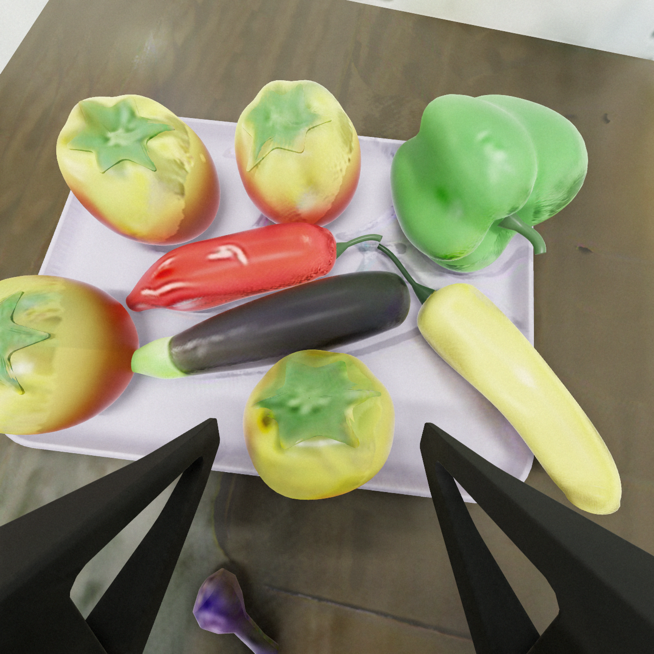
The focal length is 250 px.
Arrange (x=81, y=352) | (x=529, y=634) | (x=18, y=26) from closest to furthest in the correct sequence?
(x=529, y=634) → (x=81, y=352) → (x=18, y=26)

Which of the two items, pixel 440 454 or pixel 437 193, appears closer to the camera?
pixel 440 454

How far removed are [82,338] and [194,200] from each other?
8.6 cm

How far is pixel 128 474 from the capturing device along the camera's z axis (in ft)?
0.22

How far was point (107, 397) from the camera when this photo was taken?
0.12 meters

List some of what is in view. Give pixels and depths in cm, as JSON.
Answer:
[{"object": "yellow long pepper", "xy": [579, 457], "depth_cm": 10.8}, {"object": "red chili pepper", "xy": [226, 261], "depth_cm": 13.1}, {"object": "yellow red tomato", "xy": [299, 429], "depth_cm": 8.6}, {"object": "green bell pepper", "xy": [462, 214], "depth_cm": 11.7}, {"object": "dark purple eggplant", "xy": [335, 298], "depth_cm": 12.3}]

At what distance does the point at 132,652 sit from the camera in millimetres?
66

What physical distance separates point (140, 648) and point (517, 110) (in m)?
0.24

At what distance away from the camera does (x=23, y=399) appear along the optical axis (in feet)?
0.32

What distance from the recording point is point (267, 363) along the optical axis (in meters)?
0.13

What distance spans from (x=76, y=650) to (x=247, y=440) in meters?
0.06

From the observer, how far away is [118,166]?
0.11 metres

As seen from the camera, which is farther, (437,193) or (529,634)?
(437,193)

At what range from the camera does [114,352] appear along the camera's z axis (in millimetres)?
123

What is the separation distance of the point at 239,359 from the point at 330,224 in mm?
109

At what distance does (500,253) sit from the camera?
148 mm

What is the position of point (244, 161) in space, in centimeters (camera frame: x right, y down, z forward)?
(-4.2, -8.4, 12.6)

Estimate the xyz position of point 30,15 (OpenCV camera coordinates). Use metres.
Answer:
(-0.340, -0.358, 0.286)
